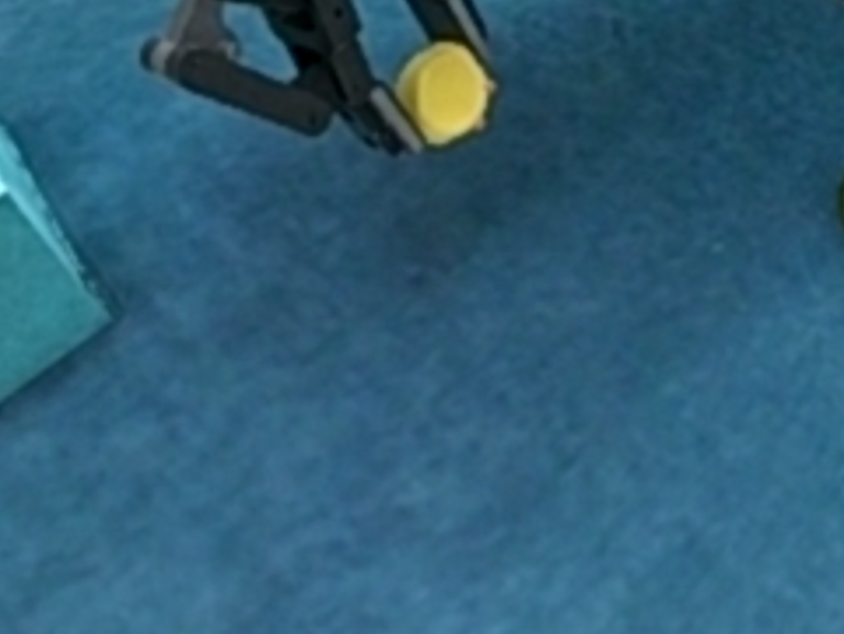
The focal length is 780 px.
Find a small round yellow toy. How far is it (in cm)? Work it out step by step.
Position in the image: (429, 85)
Edge pixels: (418, 56), (473, 129)
Span in the image = √((473 - 418)² + (129 - 56)²) = 91 px
Actual span ≈ 3.3 cm
Distance from the camera = focal length × actual span / span in the image = 780 × 3.3 / 91 = 28.3 cm
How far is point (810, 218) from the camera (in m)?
0.355
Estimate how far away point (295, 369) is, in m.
0.297
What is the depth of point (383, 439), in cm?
28.2
